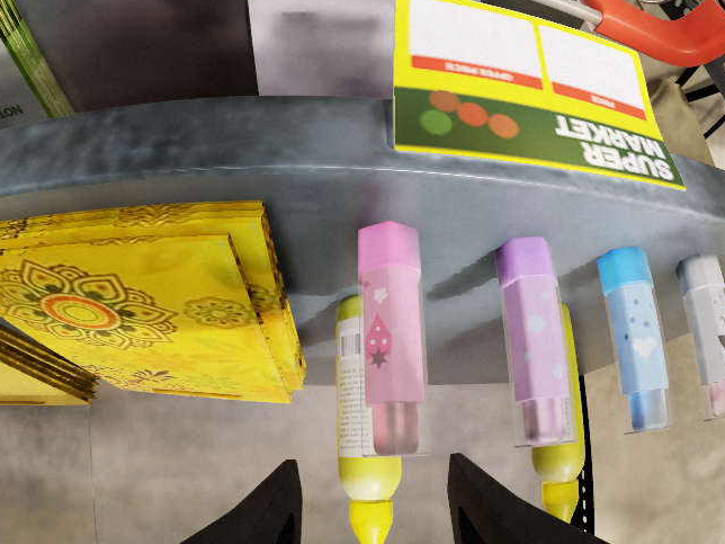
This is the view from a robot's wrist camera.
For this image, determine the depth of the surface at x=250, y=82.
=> 53.8 centimeters
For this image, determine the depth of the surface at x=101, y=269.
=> 13.2 centimeters
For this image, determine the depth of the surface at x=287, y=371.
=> 25.7 centimeters
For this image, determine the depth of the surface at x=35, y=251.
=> 11.9 centimeters
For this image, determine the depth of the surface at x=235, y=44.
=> 47.5 centimeters
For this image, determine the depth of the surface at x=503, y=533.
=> 6.1 centimeters
